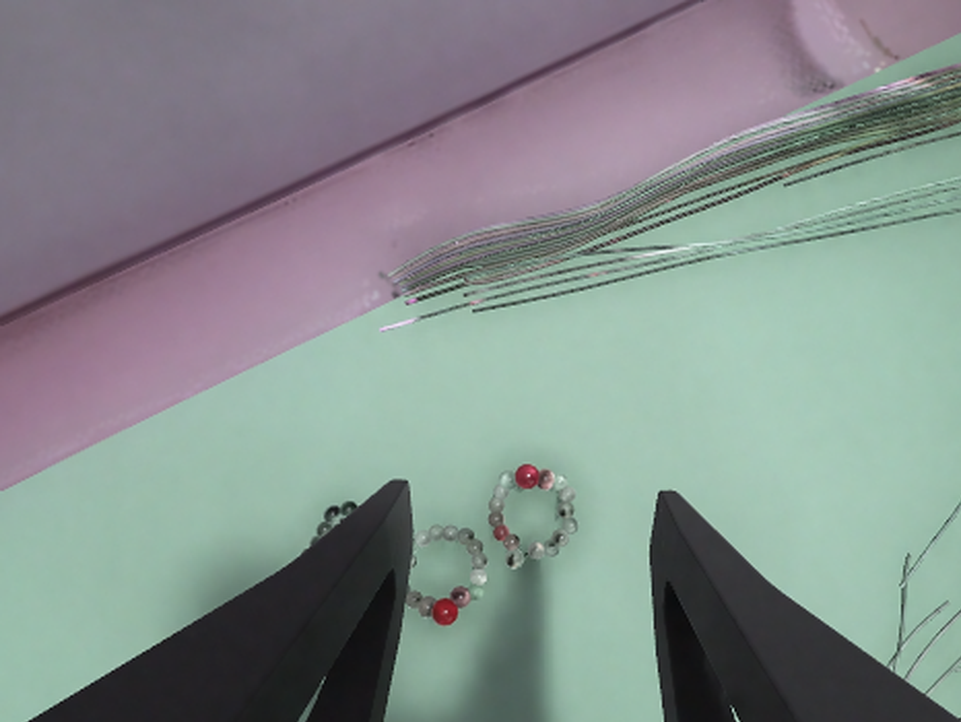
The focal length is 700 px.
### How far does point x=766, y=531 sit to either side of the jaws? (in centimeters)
6.3 cm to the right to line up with point x=766, y=531.

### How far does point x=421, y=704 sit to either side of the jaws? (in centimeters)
3.0 cm to the left to line up with point x=421, y=704.

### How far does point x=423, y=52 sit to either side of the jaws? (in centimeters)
3.1 cm to the left to line up with point x=423, y=52.

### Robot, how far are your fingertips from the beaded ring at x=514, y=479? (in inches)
approx 2.8 in

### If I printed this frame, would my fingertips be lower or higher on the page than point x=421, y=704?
In the frame, the fingertips appear higher than point x=421, y=704.

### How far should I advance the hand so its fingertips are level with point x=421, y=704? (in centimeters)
Close to 2.2 cm.

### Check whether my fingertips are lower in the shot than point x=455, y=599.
No.

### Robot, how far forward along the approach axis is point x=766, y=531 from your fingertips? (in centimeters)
5.5 cm forward.

